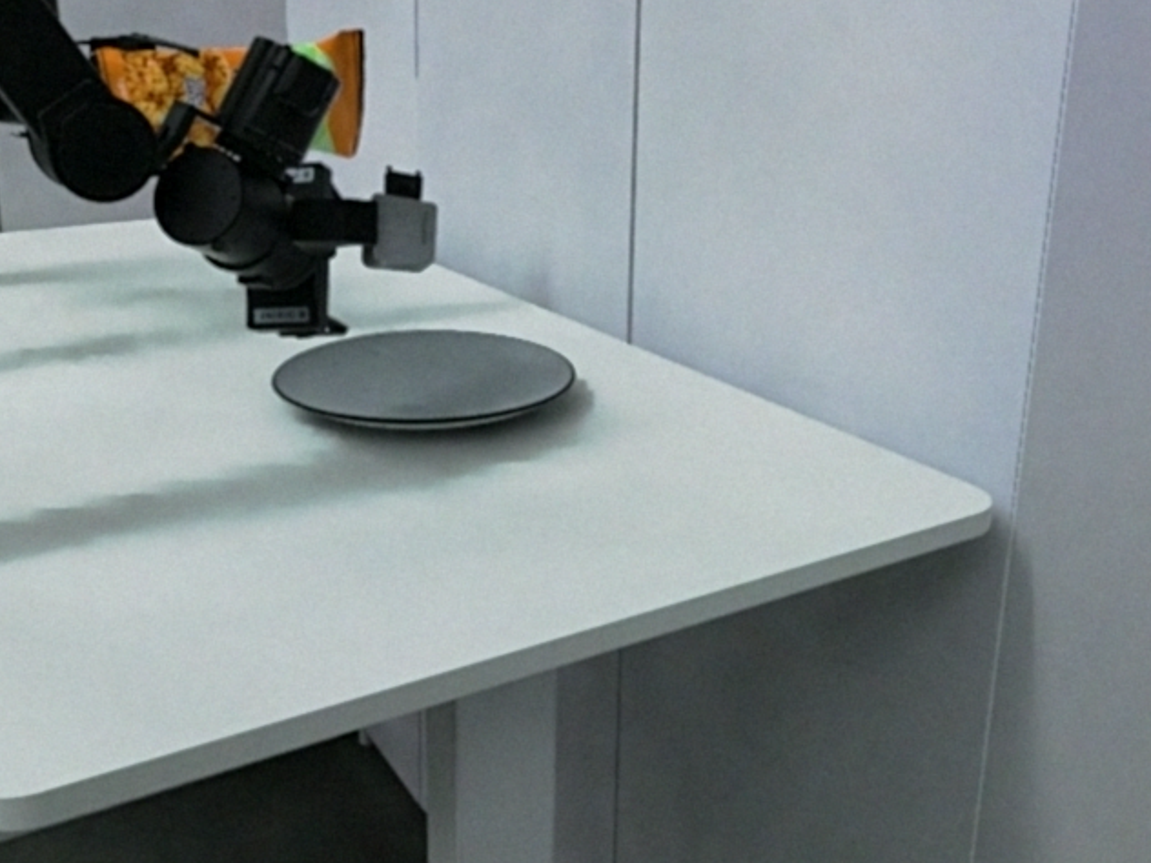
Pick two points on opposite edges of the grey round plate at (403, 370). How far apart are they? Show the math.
Actual span ~ 22.4 cm
Edge pixels: (271, 378), (575, 378)
Span in the image = 575 - 271 = 304 px
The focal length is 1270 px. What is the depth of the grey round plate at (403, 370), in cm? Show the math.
Distance from the camera = focal length * actual span / span in the image = 1270 * 22.4 / 304 = 93.6 cm
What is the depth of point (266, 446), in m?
0.854
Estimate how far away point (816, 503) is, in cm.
76.3
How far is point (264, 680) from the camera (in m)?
0.571
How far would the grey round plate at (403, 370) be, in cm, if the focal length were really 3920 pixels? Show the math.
Distance from the camera = focal length * actual span / span in the image = 3920 * 22.4 / 304 = 288.8 cm
